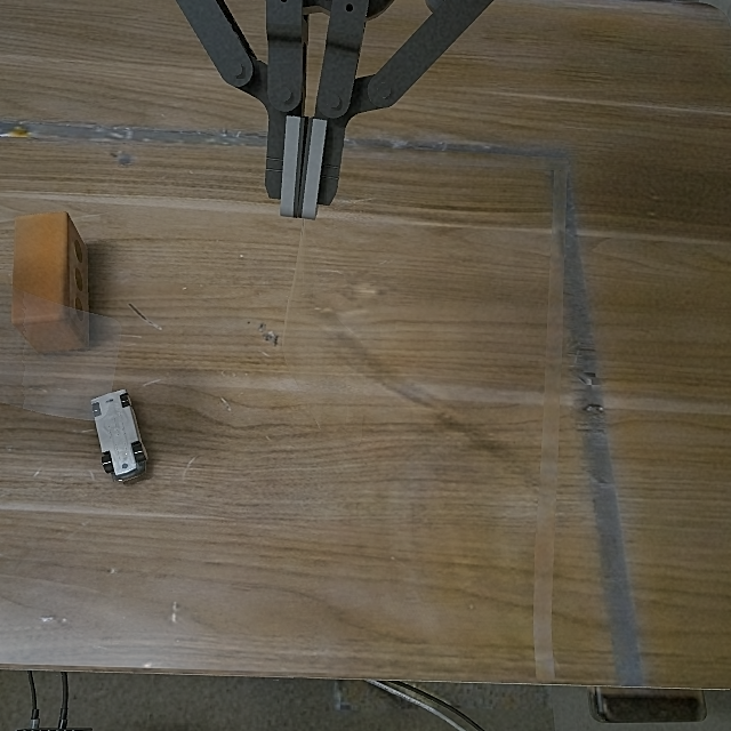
distance from camera to the surface at x=14, y=56, in centimetres? Write numbers in words.

sixty-eight centimetres

Depth to the surface at x=616, y=482, please. Report lengths in centimetres. Write numbers in words.

fifty-three centimetres

If you measured from the camera, how much farther would the surface at x=131, y=724 be than the surface at x=147, y=514, in centimetres? Write numbers in words.

seventy centimetres

Give the depth of the surface at x=573, y=562 relative to the camera. Report lengths in centimetres. Write numbers in words.

fifty centimetres

Depth estimate for the surface at x=282, y=410, please. Report lengths in centimetres. Write numbers in words.

fifty-three centimetres

Work out how far the surface at x=11, y=500 is from the camera's viewpoint. Report lengths in centimetres. Write numbers in words.

forty-nine centimetres

